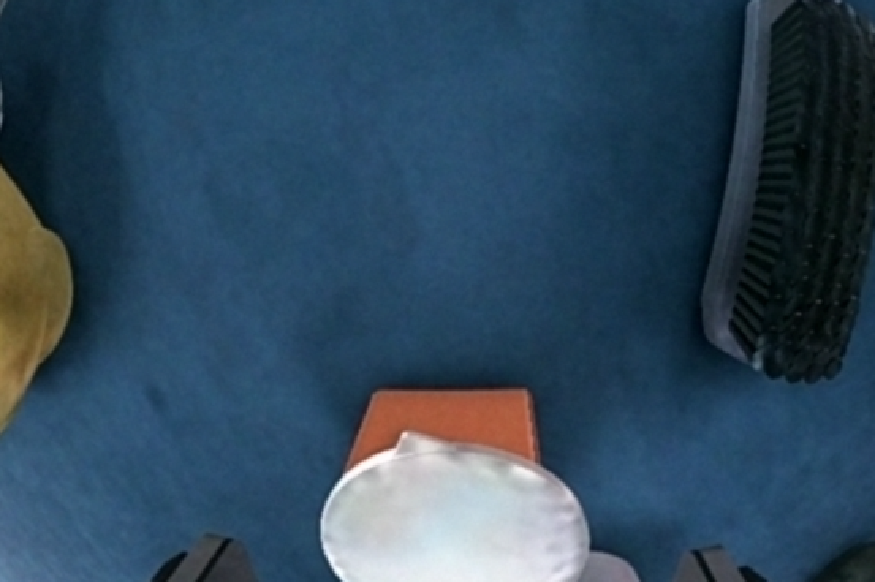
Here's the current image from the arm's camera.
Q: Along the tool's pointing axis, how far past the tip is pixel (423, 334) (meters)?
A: Around 0.046 meters forward.
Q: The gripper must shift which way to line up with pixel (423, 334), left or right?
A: For pixel (423, 334), it's left.
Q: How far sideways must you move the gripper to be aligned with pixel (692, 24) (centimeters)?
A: Maybe 6.0 centimeters to the right.
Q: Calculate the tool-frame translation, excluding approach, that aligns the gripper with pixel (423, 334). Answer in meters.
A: To center pixel (423, 334) on the tool axis, the gripper moves 0.011 meters to the left and 0.037 meters up.
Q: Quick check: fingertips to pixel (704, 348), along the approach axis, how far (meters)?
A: Looks like 0.047 meters.
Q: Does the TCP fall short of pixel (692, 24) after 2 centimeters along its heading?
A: Yes
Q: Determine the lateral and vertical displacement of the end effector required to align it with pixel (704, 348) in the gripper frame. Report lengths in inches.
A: You'd move 2.6 inches to the right and 1.2 inches up.
